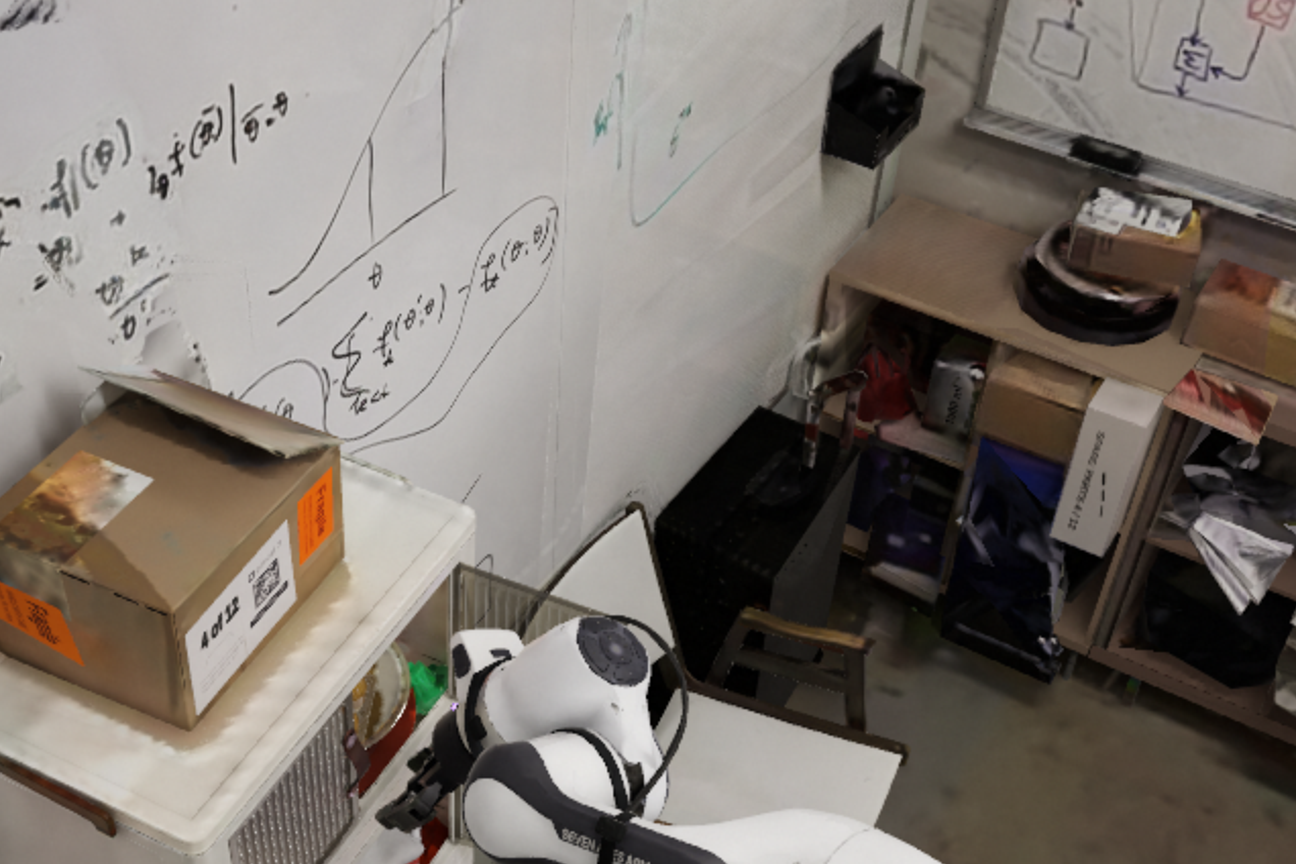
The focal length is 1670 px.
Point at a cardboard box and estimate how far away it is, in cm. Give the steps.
Pixel: (243, 520)
Edge pixels: (93, 692), (217, 391)
Size in the image = √((217 − 93)² + (692 − 391)²) = 326 px
Actual size ≈ 29.1 cm
Depth = focal length × actual size / size in the image = 1670 × 29.1 / 326 = 149.1 cm
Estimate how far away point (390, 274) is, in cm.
197.8
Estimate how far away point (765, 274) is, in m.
3.09
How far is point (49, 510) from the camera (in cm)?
142.7
